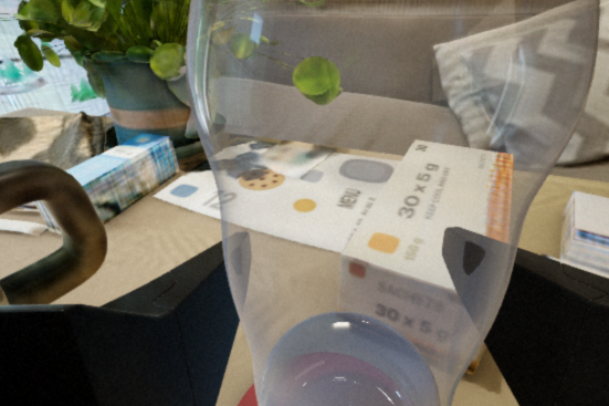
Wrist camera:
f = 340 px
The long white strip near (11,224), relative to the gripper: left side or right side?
left
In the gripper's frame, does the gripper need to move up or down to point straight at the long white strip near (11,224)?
down
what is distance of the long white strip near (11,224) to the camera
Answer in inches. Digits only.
11.3
